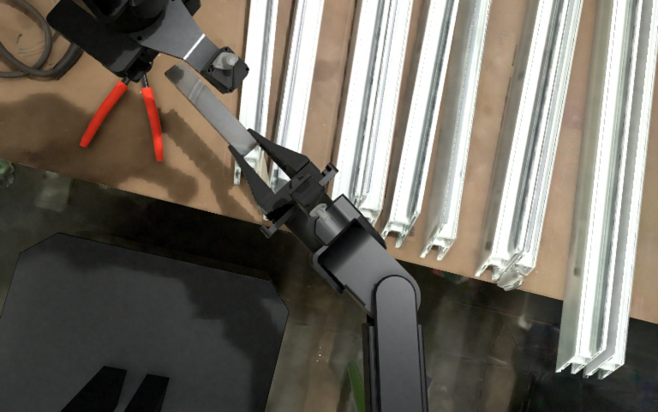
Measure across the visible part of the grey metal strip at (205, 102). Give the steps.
True span ~ 12.1 cm
Edges: (172, 66), (251, 151)
Span in pixels = sqrt((251 - 172)**2 + (151 - 66)**2) = 116 px
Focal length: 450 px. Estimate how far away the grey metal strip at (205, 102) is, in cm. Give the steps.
Depth = focal length * true span / span in pixels = 450 * 12.1 / 116 = 46.9 cm
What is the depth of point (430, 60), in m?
0.62
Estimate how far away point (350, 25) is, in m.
0.63
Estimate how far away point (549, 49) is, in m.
0.65
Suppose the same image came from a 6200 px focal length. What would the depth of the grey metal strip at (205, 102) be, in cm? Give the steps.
Depth = focal length * true span / span in pixels = 6200 * 12.1 / 116 = 646.7 cm
